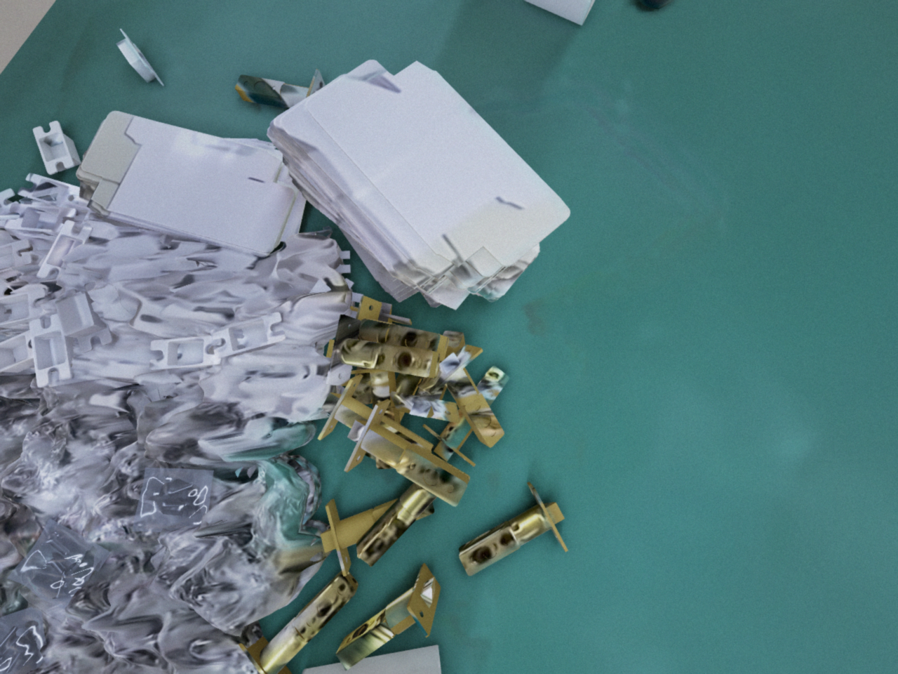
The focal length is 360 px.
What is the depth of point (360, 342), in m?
0.283
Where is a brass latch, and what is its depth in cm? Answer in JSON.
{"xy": [551, 515], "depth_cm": 31.3}
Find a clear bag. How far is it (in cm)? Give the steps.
Pixel: (274, 492)
Endpoints: (242, 478), (269, 539)
Apparent size = sqrt((269 - 242)**2 + (539 - 478)**2) = 67 px
Physical size ~ 5.4 cm
Depth = focal length * physical size / apparent size = 360 * 5.4 / 67 = 29.0 cm
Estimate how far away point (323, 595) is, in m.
0.297
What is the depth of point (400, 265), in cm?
25.9
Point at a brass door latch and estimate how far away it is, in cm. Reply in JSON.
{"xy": [453, 485], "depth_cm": 25.6}
